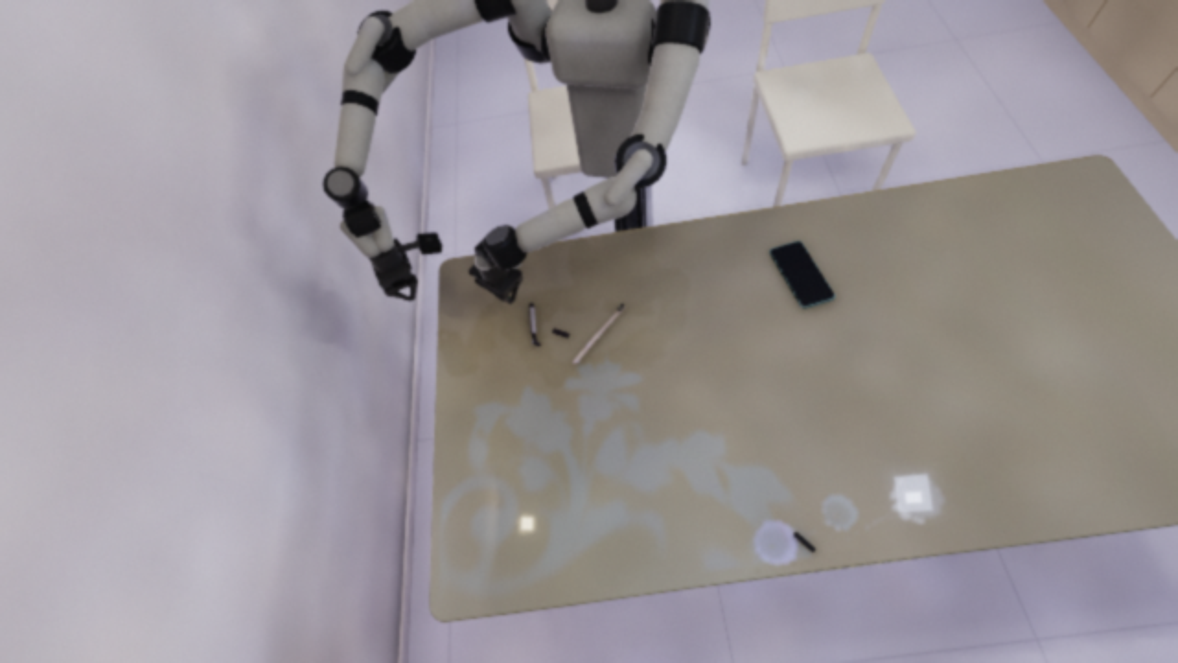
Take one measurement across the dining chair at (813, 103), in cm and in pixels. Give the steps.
Physical size ≈ 51.2 cm
Edge pixels: (750, 103), (900, 103)
Apparent size = 900 − 750 = 150 px
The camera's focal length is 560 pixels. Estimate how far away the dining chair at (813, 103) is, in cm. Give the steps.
Depth = focal length × physical size ÷ apparent size = 560 × 51.2 ÷ 150 = 191.1 cm
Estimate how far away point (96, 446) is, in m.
0.794
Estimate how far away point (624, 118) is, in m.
1.194
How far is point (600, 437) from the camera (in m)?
1.120
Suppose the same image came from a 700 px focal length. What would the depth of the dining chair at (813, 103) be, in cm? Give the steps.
Depth = focal length × physical size ÷ apparent size = 700 × 51.2 ÷ 150 = 238.9 cm
